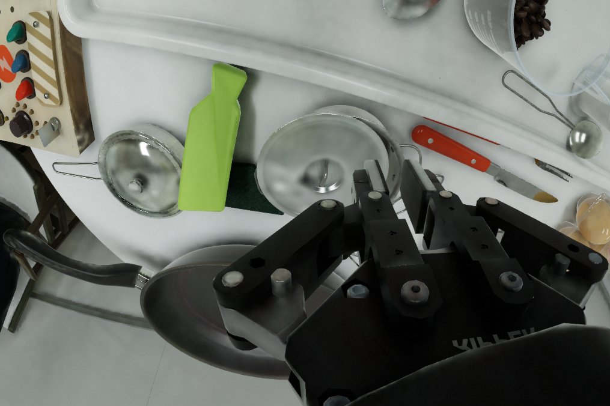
Input: From the jaws, how far left or right is the clear measuring jug at pixel 585,36, in metres?
Output: right by 0.137 metres
Input: does the lime green slab at pixel 202,145 fall within 0.08 metres of gripper tips
Output: no
Input: lateral delta fingertips to the wooden busy board at pixel 18,55
(Unit: metres)
Output: left by 0.304 metres
Input: Which way should the end effector shift to line up with the spot at pixel 67,47, left or right?
Output: left
Input: How far should the fingers shift up or down, in the wrist frame, to be in line with the wooden busy board at pixel 18,55, in metres?
Output: up by 0.086 metres
Input: How far must you still advance to be level with the clear measuring jug at pixel 585,36, in metres?
Output: 0.025 metres
